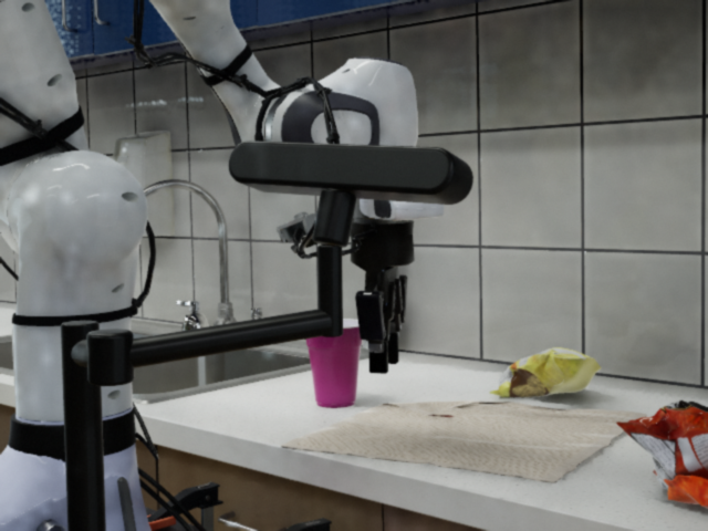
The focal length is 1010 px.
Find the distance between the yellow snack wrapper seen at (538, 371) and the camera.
1.43m
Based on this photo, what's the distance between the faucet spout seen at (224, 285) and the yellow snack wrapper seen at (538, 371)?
0.88m
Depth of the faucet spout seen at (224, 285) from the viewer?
2.13m
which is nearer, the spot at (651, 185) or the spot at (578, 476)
the spot at (578, 476)
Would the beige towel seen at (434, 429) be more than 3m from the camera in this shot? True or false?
false
